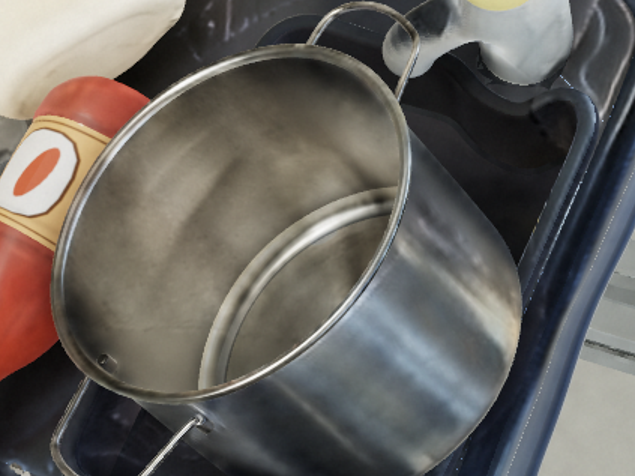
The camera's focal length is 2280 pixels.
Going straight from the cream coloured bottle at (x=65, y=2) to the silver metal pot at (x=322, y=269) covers 9.6 cm.
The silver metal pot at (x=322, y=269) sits 58.9 cm from the camera.
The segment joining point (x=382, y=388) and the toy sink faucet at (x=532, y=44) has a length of 10.6 cm.
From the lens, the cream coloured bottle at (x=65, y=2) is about 56.7 cm away.
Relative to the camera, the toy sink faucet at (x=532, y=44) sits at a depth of 56.6 cm.
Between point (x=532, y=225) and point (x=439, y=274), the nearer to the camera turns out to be point (x=439, y=274).
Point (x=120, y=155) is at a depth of 55.3 cm.
